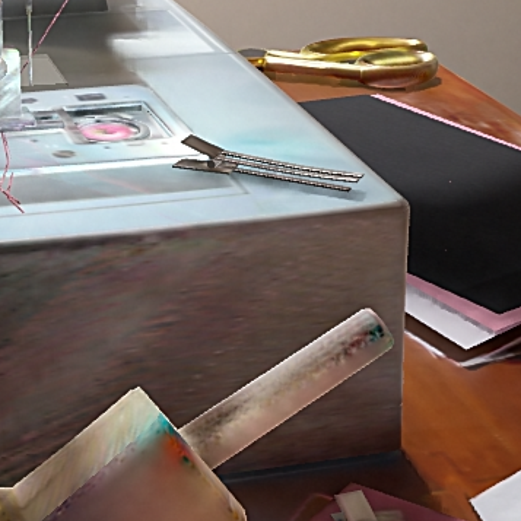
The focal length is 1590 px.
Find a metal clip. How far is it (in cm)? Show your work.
Location: (221, 164)
Opposite edges: (202, 154), (363, 176)
Span in pixels = √((363 - 202)² + (176 - 154)²) = 162 px
Real span ≈ 5.0 cm
Depth = focal length × real span / span in pixels = 1590 × 5.0 / 162 = 49.1 cm
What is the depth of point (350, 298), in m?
0.480
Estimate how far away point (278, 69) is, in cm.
91.8
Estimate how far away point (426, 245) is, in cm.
64.8
